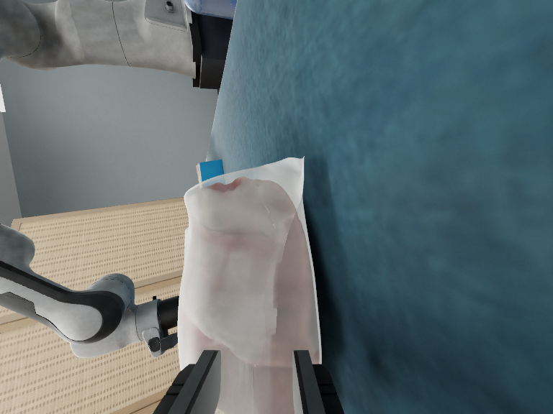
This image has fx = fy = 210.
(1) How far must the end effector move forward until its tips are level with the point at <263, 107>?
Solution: 7.4 cm
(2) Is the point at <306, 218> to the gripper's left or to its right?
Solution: Right
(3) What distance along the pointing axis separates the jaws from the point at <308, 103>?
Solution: 1.6 cm
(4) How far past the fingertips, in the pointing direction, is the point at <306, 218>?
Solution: 4.0 cm
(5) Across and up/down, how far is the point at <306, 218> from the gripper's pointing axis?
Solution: 2.7 cm to the right, 6.8 cm up
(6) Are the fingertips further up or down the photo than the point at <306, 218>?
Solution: Down
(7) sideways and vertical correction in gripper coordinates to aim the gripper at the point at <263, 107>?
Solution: 0.2 cm to the left, 15.6 cm up
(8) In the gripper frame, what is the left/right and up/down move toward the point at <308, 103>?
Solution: 2.5 cm to the right, 12.8 cm up
